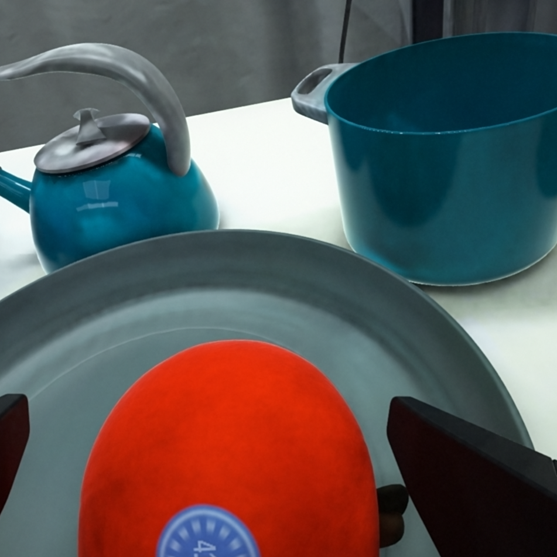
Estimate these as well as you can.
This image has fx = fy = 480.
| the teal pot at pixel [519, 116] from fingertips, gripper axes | right by 168 mm / up by 76 mm / forward by 160 mm |
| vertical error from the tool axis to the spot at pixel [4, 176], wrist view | up by 42 mm |
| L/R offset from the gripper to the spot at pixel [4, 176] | left by 127 mm |
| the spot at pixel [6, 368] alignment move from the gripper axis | left by 101 mm / down by 50 mm |
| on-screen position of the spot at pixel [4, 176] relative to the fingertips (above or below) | above |
